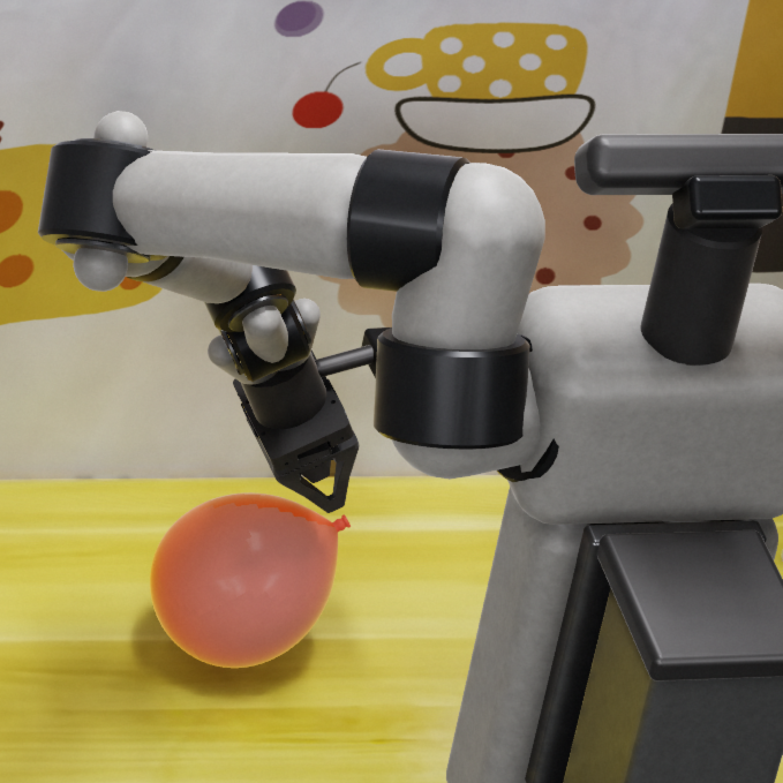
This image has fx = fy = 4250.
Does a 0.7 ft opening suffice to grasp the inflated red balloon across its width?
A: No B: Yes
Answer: B: Yes
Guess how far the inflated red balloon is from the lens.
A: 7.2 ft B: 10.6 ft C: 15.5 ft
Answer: B: 10.6 ft
